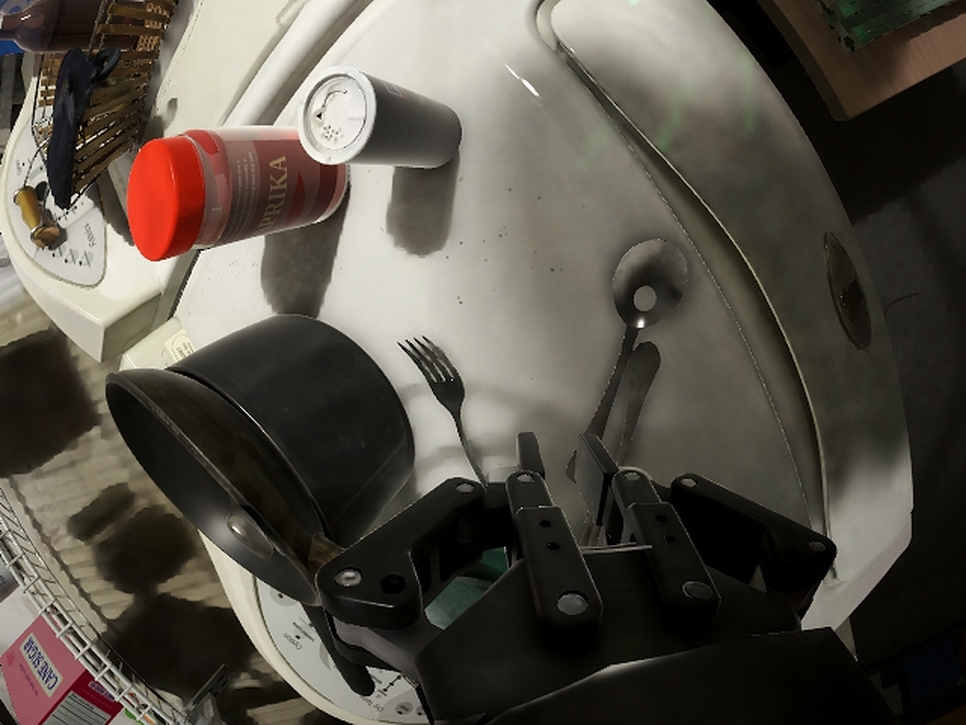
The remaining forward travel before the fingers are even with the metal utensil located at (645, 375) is 6.5 cm.
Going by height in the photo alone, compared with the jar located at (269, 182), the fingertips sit lower.
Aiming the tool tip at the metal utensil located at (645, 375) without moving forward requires 6.3 cm to the right and 1.5 cm up.
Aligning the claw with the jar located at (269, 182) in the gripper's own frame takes 14.0 cm to the left and 12.4 cm up.
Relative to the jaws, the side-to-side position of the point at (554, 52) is 0.9 cm to the right.
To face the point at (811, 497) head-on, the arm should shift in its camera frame down.
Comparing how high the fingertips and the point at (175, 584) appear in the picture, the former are higher.
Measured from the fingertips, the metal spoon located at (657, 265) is 11.0 cm away.
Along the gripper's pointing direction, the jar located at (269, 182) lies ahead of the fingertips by 4.2 cm.
